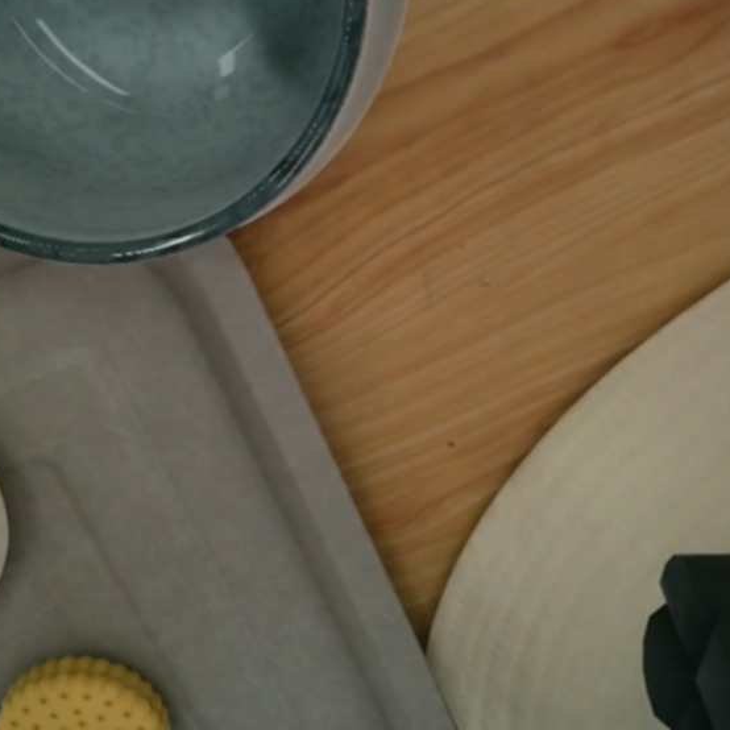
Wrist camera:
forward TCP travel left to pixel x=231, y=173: 13 centimeters
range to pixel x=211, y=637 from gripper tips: 21 centimeters
